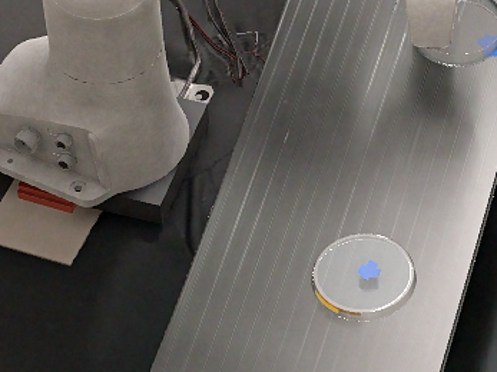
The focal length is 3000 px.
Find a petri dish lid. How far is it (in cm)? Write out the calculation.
Location: (358, 265)
Edge pixels: (311, 277), (416, 277)
Span in pixels = 416 - 311 = 105 px
True span ≈ 9.6 cm
Distance = focal length × true span / span in pixels = 3000 × 9.6 / 105 = 274.3 cm
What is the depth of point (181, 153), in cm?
298.5
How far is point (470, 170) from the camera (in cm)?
282.0
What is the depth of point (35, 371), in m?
2.86
